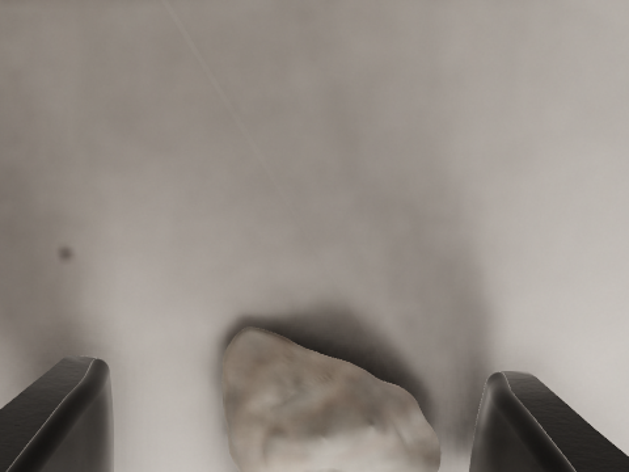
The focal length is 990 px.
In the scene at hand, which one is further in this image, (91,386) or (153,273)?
(153,273)

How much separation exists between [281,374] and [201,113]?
0.035 m

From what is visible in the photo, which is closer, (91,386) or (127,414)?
(91,386)

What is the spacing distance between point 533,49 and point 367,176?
2.7cm

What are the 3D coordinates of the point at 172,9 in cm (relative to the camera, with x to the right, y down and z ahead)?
(-1.8, -2.8, 12.4)

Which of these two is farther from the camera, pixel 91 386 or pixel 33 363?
pixel 33 363

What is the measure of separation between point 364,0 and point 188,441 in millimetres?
64

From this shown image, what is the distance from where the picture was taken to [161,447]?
136 mm

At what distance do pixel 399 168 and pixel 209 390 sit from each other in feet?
0.130

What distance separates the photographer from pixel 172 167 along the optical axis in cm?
12.8

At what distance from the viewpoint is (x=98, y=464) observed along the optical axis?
0.112m

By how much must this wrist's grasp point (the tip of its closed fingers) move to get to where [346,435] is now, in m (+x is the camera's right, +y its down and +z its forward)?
(0.007, 0.000, -0.004)

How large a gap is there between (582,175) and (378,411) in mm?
41

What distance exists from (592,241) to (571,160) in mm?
11

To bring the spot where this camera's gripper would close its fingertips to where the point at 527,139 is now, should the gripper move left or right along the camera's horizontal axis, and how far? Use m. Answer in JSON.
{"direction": "right", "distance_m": 0.031}

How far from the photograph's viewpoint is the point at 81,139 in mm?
127

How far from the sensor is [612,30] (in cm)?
12.6

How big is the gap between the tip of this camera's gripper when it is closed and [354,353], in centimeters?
1.4

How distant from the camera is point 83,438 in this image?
0.106m

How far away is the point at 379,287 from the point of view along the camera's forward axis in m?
0.132

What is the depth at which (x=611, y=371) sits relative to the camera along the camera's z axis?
13.6 centimetres

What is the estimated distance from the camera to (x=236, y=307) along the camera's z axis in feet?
0.434

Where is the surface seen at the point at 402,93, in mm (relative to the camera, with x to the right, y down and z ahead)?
(11, -18, 127)

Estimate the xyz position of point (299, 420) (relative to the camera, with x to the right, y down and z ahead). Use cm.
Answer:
(-0.2, 2.3, 12.4)
